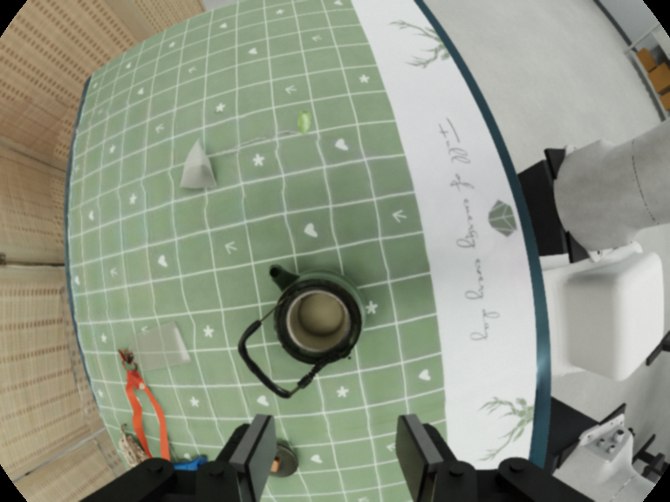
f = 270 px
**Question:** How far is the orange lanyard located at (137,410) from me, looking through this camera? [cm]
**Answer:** 27.3 centimetres

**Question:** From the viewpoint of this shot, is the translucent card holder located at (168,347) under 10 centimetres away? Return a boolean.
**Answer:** false

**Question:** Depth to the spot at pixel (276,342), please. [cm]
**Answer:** 28.9 centimetres

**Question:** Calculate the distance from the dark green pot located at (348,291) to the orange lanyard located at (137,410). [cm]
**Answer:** 35.6 centimetres

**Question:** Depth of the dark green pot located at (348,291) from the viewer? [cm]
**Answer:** 23.5 centimetres

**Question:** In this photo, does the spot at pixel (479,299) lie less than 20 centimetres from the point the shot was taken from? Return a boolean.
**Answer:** false

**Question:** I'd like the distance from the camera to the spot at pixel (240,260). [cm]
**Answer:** 29.7 centimetres

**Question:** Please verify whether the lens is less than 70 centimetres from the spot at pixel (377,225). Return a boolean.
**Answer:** true

